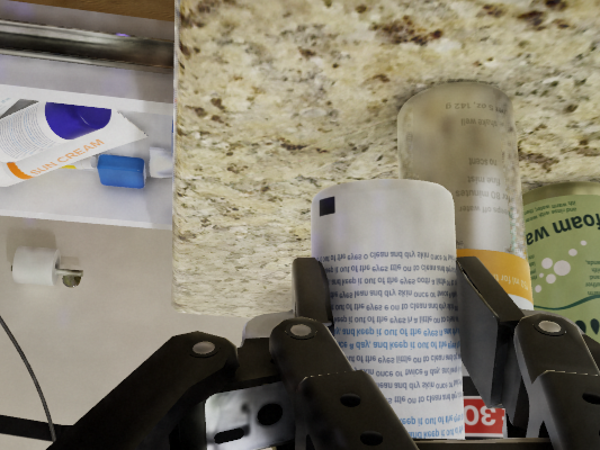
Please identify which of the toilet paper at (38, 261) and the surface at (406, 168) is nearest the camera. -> That would be the surface at (406, 168).
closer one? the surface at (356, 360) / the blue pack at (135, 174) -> The surface at (356, 360) is closer to the camera.
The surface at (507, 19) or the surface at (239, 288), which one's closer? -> The surface at (507, 19) is the nearer one.
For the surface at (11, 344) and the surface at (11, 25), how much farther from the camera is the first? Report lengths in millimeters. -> 1265 mm.
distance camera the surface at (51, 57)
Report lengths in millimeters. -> Its depth is about 430 mm.
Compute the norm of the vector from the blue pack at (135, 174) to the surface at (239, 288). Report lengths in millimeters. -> They're about 150 mm apart.
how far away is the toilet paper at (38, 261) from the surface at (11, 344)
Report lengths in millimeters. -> The distance is about 238 mm.
